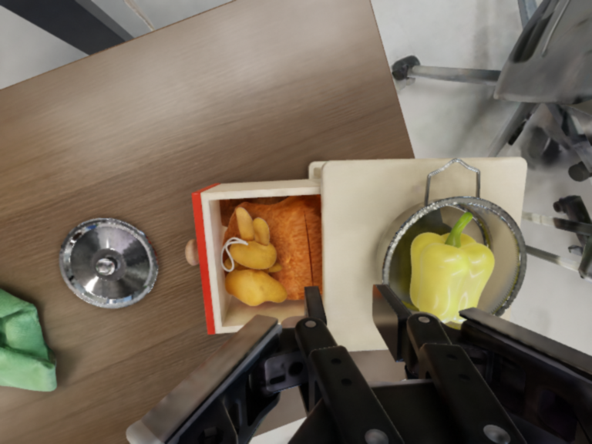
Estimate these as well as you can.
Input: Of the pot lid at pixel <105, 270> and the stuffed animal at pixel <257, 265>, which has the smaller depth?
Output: The stuffed animal is in front.
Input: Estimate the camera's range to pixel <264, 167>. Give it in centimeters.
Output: Pixel <264, 167> sits about 32.5 centimeters away.
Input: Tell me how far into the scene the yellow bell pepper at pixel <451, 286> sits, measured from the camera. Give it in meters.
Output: 0.197 meters from the camera.
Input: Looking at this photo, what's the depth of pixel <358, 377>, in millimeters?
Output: Close to 85 millimeters.
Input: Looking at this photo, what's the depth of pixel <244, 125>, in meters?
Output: Roughly 0.316 meters.
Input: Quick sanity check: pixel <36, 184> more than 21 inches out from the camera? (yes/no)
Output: No.
